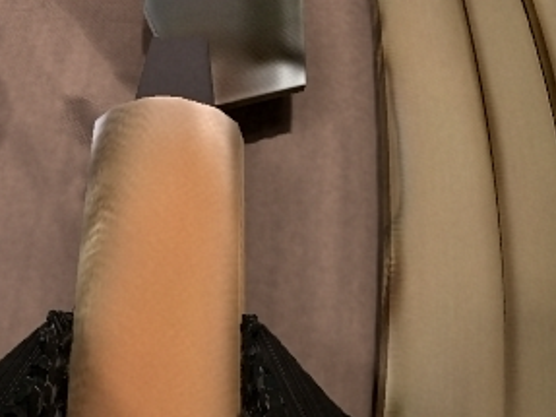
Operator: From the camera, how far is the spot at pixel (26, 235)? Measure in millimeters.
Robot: Looks like 116 millimeters.
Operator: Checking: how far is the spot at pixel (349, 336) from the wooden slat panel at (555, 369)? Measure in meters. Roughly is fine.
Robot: That's roughly 0.05 meters.
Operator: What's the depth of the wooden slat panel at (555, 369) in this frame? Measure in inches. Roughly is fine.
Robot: That's 5 inches.
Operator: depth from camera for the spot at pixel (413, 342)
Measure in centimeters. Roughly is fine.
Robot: It's 12 centimeters away.
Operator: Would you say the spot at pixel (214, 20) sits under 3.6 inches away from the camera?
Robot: no
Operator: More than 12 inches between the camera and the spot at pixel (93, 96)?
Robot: no
